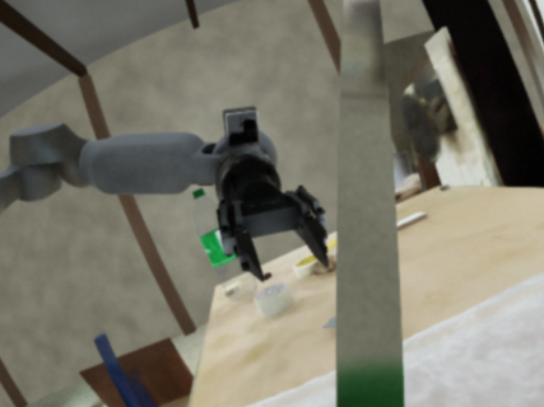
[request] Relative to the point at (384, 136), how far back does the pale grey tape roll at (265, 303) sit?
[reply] 67.2 centimetres
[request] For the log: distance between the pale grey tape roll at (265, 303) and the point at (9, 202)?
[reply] 53.0 centimetres
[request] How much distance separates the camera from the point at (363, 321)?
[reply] 11.6 centimetres
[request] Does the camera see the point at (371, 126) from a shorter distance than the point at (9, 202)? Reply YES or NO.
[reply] YES
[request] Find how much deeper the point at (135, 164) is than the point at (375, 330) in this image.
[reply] 41.5 centimetres
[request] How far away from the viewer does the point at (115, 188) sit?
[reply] 54.6 centimetres
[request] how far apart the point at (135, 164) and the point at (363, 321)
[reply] 47.5 centimetres
